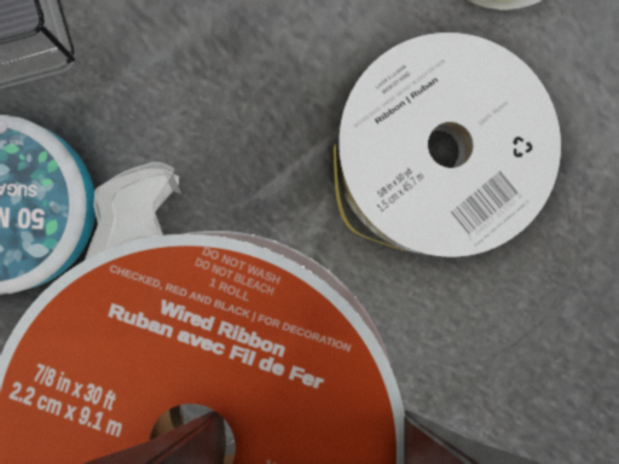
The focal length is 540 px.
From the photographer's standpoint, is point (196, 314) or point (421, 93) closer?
point (196, 314)

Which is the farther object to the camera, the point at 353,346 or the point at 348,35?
the point at 348,35

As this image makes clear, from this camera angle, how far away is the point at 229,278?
0.122m

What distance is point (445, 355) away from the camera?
26.2cm

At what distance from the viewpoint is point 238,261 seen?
4.79 inches

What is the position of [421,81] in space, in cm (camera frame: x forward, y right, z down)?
(24.0, 4.9, -6.6)

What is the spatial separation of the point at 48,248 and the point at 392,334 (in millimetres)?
160

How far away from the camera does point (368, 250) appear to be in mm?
260

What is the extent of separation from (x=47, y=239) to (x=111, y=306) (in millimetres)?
129

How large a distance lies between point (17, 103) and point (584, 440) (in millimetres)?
315

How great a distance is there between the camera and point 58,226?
23.4 centimetres

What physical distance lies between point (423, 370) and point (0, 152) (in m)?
0.215

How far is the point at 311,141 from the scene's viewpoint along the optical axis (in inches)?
9.95

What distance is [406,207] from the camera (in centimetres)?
23.9

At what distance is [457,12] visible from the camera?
26.1 centimetres

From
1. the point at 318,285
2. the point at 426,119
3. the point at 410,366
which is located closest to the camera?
the point at 318,285

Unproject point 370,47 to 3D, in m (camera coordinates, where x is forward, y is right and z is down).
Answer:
(0.260, 0.029, -0.088)
